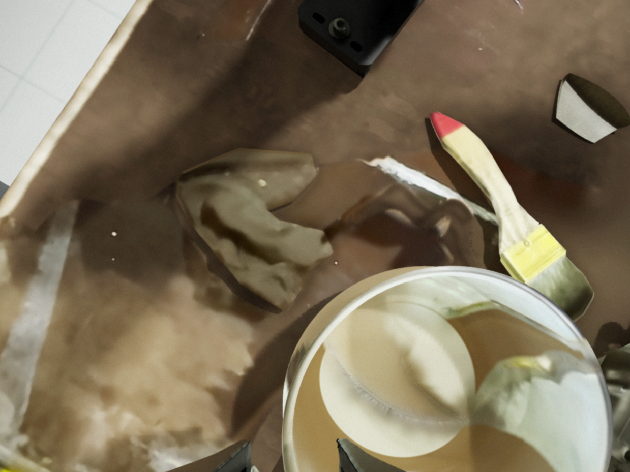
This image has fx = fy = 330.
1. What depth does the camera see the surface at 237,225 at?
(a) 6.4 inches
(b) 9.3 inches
b
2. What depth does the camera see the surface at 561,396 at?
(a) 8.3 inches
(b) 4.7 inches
a
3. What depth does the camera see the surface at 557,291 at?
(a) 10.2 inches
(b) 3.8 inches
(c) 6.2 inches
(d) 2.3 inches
a
